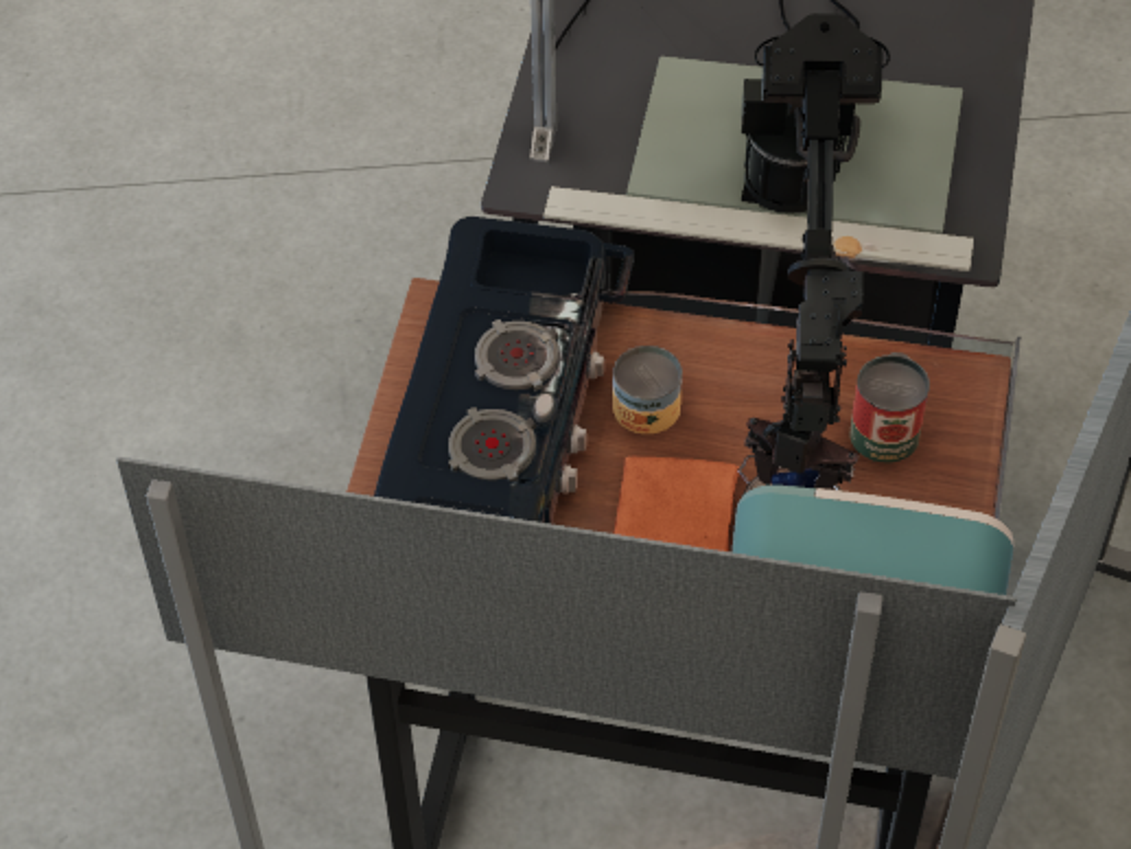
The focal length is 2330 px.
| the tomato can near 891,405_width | 0.06 m |
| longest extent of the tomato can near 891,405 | 0.10 m |
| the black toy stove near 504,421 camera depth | 2.21 m |
